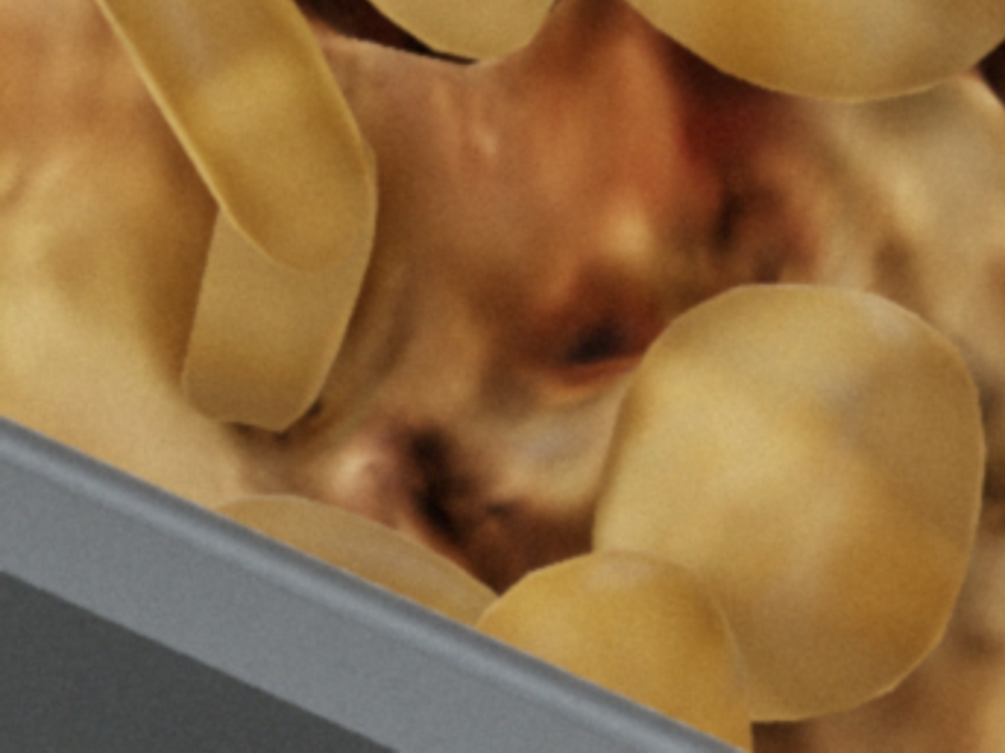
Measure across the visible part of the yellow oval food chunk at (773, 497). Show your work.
Physical size: about 2.6 cm
Edges: (604, 460), (972, 542)
Apparent size = sqrt((972 - 604)^2 + (542 - 460)^2) = 377 px
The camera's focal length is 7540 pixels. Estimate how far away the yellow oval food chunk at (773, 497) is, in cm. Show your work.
Distance from the camera = focal length * physical size / apparent size = 7540 * 2.6 / 377 = 52.0 cm
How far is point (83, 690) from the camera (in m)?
0.138
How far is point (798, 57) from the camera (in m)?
0.502
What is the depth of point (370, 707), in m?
0.138
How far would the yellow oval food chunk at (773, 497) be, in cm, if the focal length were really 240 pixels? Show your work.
Distance from the camera = focal length * physical size / apparent size = 240 * 2.6 / 377 = 1.7 cm
